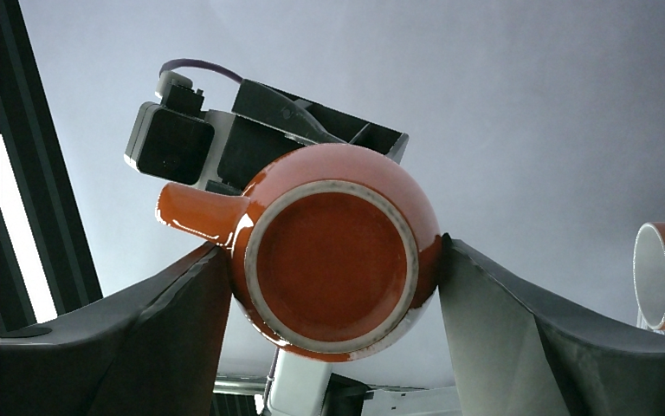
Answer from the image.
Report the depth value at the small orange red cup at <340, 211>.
Approx. 116 mm.

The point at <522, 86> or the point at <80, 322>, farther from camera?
The point at <522, 86>.

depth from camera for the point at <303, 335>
Approx. 115 mm.

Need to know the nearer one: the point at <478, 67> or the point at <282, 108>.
The point at <282, 108>.

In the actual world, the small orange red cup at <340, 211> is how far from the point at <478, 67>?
Approx. 646 mm.

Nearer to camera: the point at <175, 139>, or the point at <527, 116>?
The point at <175, 139>.

